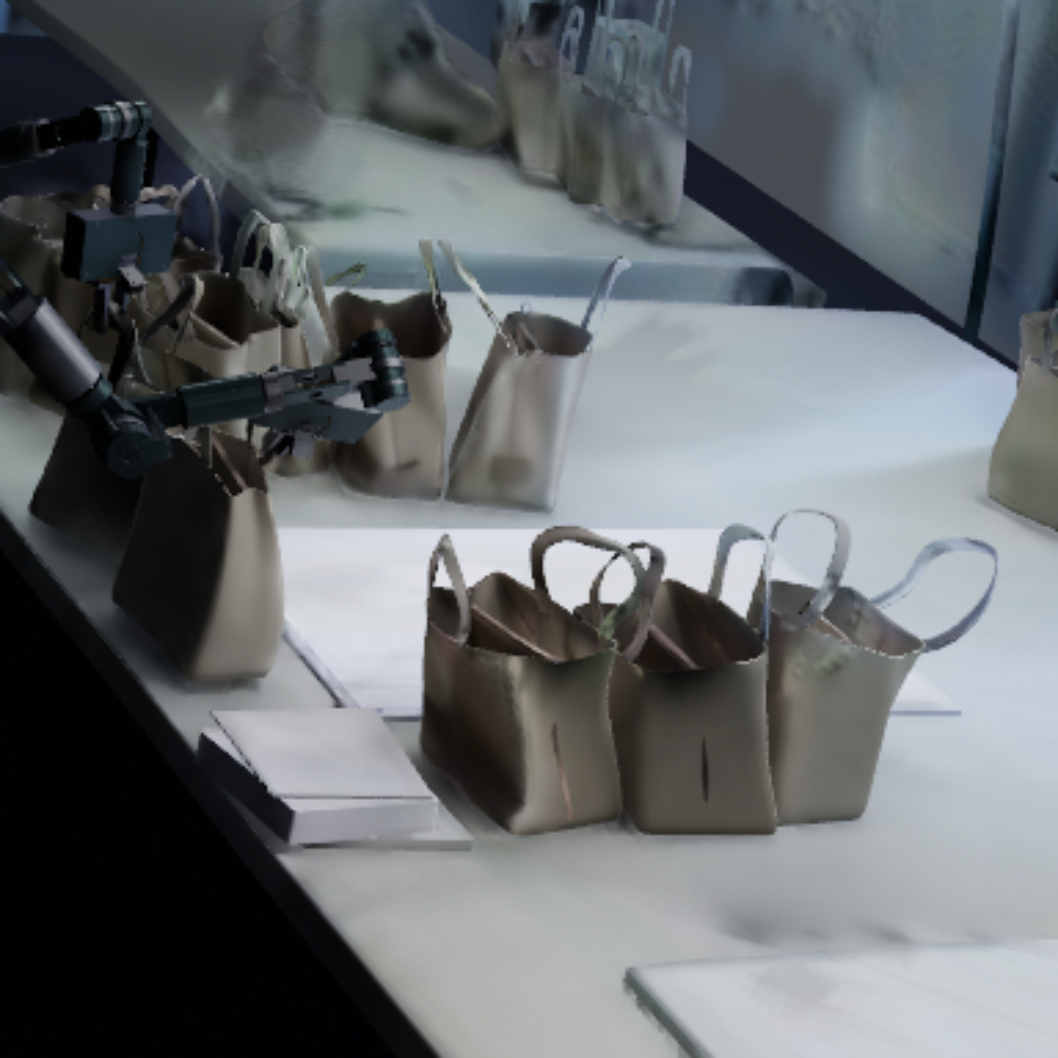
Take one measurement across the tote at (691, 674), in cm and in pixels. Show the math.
Actual size ≈ 31.4 cm
Endpoints: (691, 587), (691, 834)
Size in the image = 834 - 587 = 247 px
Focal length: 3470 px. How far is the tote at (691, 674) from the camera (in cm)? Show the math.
Distance from the camera = focal length * actual size / size in the image = 3470 * 31.4 / 247 = 441.1 cm
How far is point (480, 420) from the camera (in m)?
5.189
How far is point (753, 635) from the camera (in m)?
4.254
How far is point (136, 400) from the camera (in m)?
4.133
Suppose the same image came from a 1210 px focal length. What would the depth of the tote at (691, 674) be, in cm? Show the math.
Distance from the camera = focal length * actual size / size in the image = 1210 * 31.4 / 247 = 153.8 cm
